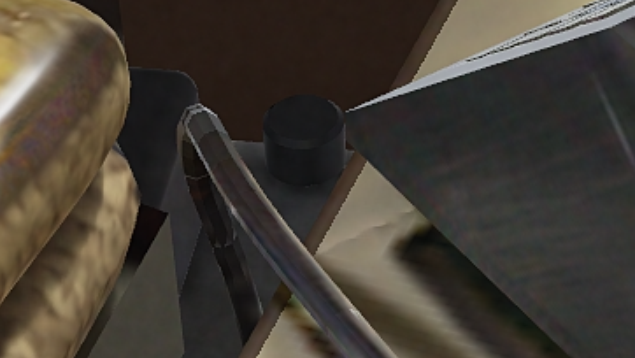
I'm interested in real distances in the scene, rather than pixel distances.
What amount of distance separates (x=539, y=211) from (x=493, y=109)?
0.061 ft

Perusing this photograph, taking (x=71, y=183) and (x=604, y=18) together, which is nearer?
(x=604, y=18)

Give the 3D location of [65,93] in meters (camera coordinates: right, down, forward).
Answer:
(-0.044, -0.015, 0.429)

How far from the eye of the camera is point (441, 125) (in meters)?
0.42

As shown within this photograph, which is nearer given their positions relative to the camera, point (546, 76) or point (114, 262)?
point (546, 76)

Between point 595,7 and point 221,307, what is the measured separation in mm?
709

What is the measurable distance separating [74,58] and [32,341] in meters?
0.05

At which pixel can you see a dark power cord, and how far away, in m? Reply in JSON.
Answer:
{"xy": [246, 199], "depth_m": 0.434}

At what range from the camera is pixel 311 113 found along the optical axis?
1181 millimetres

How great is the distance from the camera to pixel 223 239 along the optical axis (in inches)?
20.77

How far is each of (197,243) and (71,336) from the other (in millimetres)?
717

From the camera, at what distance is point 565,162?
1.275ft

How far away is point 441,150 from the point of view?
0.42 meters

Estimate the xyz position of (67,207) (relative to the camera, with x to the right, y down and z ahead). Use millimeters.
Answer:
(-44, 5, 432)

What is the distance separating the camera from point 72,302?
0.44 m

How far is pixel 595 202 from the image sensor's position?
15.16 inches

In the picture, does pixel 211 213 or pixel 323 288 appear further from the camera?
pixel 211 213

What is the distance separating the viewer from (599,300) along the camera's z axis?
39.5cm
